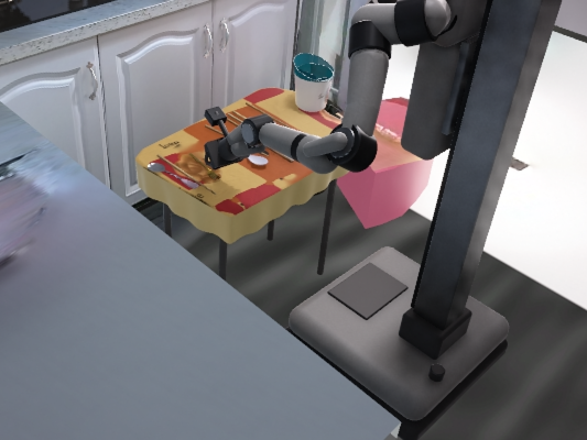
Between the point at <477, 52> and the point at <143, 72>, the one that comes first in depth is the point at <477, 52>.
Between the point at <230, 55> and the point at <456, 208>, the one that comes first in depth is the point at <456, 208>.
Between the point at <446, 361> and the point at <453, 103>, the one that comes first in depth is the point at <453, 103>.
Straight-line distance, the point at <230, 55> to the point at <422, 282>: 3.6 feet.
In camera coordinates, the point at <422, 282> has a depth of 6.2 feet.
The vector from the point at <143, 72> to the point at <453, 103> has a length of 3.4 feet.
